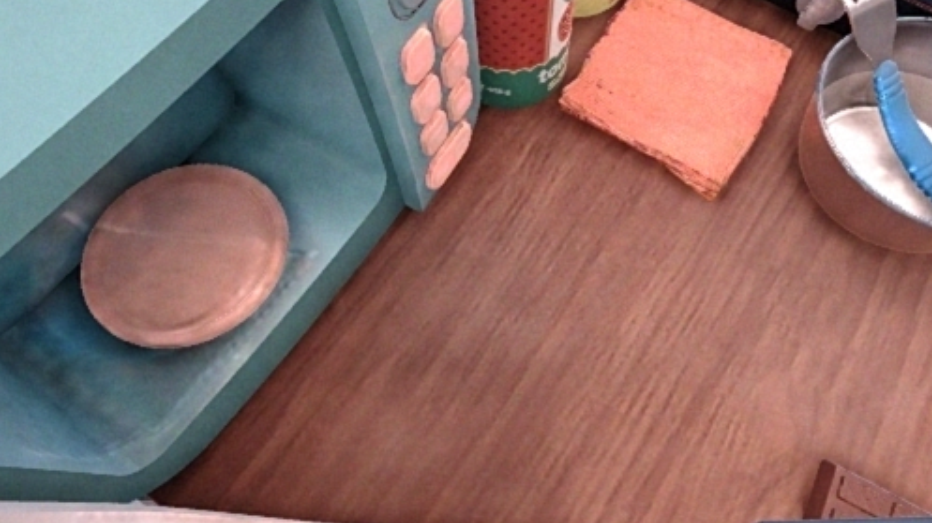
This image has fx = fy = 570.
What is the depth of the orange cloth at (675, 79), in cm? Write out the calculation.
True span ≈ 10.1 cm
Edges: (604, 35), (759, 131)
Span in the image = √((759 - 604)² + (131 - 35)²) = 182 px
Depth = focal length · true span / span in the image = 570 · 10.1 / 182 = 31.6 cm
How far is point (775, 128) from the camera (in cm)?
30.7
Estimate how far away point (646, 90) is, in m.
0.30
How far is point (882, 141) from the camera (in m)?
0.30
